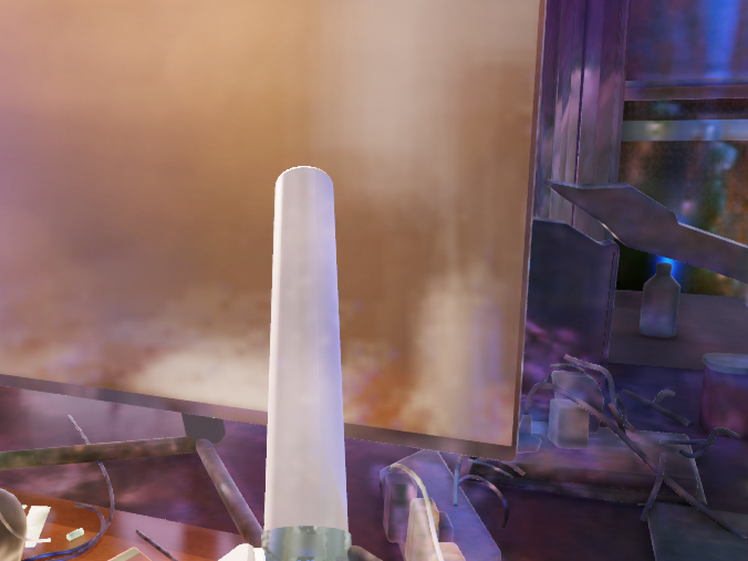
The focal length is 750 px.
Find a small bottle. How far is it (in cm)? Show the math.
Location: (656, 297)
Endpoints: (656, 337), (664, 262)
Apparent span = sqrt((664 - 656)^2 + (337 - 262)^2) = 75 px
True span: about 13.4 cm
Depth = focal length * true span / apparent span = 750 * 13.4 / 75 = 134.0 cm
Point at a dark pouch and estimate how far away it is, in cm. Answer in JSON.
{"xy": [715, 556], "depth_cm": 61.1}
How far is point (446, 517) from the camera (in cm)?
61.5
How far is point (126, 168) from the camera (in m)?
0.577
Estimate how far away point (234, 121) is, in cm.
53.4
